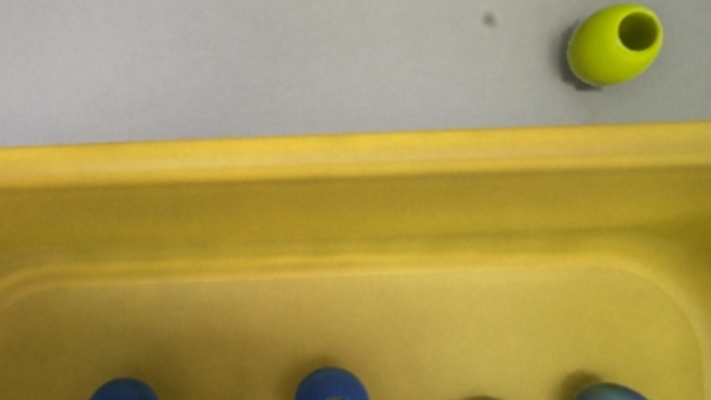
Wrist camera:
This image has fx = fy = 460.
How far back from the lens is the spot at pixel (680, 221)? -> 126 millimetres
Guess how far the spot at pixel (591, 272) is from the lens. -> 140 millimetres
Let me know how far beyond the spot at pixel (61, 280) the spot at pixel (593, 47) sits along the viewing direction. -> 29 millimetres
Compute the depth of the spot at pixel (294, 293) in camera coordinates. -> 121 millimetres
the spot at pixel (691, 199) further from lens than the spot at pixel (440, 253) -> No
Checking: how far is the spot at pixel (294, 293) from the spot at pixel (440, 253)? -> 40 millimetres
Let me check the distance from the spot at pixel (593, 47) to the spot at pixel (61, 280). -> 147 millimetres
